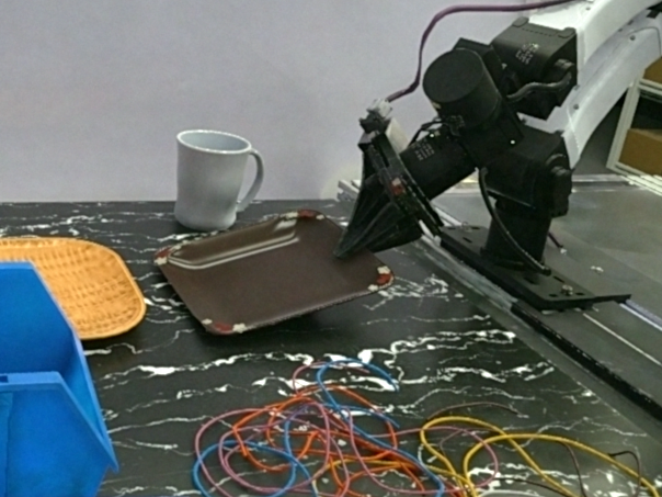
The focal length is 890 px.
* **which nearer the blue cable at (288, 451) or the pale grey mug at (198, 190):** the blue cable
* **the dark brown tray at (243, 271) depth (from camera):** 0.864 m
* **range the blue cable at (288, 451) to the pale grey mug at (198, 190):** 0.431 m
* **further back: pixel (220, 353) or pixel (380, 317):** pixel (380, 317)
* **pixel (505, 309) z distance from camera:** 0.945 m
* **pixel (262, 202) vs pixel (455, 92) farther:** pixel (262, 202)
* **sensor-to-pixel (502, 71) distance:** 0.821 m
